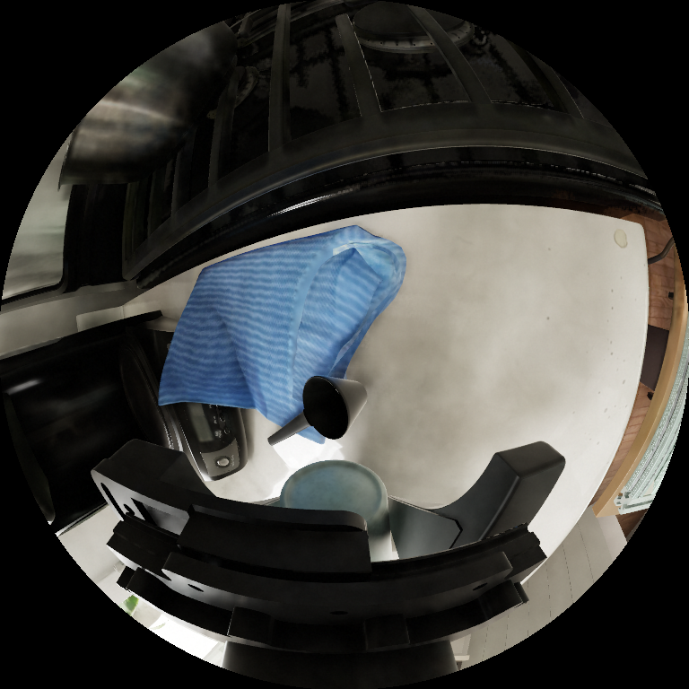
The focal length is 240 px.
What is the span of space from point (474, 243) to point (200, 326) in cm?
19.1

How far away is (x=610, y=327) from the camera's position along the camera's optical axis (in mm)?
74

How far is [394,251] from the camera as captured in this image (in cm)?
11.6

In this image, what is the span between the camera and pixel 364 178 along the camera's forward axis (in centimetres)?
10.9

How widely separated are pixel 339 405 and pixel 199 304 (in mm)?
137

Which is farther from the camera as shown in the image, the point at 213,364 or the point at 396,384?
the point at 213,364

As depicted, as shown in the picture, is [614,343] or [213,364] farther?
[213,364]

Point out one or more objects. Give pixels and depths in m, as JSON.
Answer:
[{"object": "black coffee scoop", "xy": [334, 418], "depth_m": 0.131}, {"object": "blue cloth", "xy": [298, 293], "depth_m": 0.142}, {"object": "stove", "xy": [239, 189], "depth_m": 0.101}]

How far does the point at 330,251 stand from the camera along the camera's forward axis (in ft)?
0.421

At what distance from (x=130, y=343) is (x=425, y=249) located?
0.261m

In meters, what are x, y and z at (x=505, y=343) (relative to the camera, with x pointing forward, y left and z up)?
(0.105, -0.084, 0.001)

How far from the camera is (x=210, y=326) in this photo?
0.167m

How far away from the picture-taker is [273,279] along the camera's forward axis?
0.147 metres

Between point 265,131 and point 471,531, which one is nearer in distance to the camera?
point 471,531

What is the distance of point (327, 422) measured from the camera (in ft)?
0.424

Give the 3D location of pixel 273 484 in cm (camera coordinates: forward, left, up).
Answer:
(20.4, 7.2, -14.0)

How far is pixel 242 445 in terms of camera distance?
0.614ft
